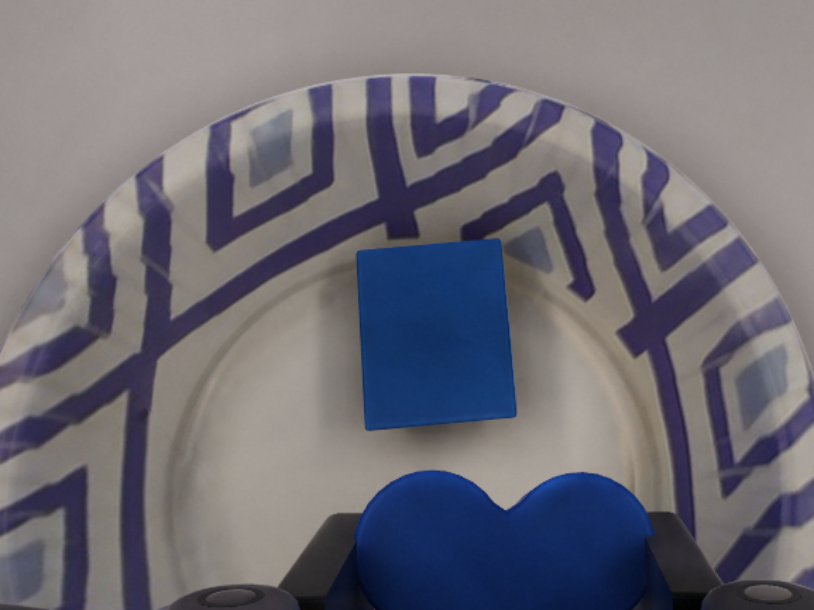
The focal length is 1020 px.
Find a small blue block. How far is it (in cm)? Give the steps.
Location: (447, 368)
Opposite edges: (426, 244), (441, 423)
Size in the image = sqrt((441 - 426)**2 + (423 - 244)**2) = 180 px
True size ~ 3.6 cm
Distance = focal length * true size / size in the image = 1020 * 3.6 / 180 = 20.4 cm
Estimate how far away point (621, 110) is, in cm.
23.4
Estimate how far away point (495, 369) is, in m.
0.198
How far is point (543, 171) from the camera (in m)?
0.196
